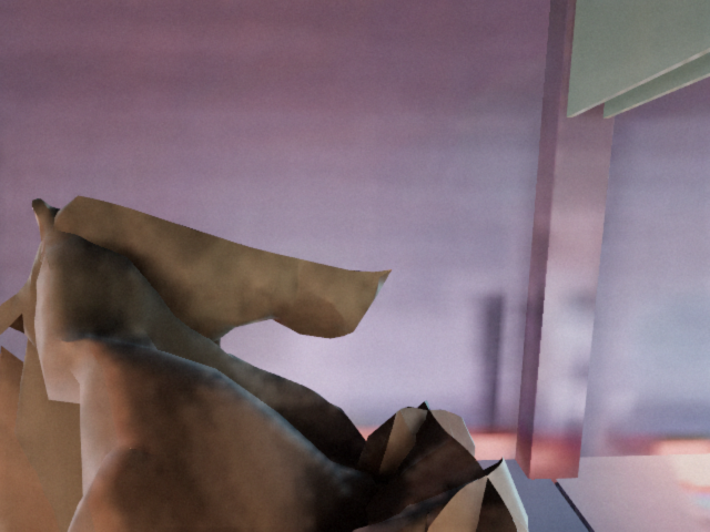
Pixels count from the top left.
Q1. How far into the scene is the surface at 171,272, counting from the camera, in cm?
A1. about 10.0 cm

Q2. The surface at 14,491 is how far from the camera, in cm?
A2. about 12.2 cm

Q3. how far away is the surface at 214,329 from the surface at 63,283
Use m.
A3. about 0.028 m

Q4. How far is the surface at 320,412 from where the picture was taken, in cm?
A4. about 11.5 cm

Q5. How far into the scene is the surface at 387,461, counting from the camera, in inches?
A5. about 2.9 in

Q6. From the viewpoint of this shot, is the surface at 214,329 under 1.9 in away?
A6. no

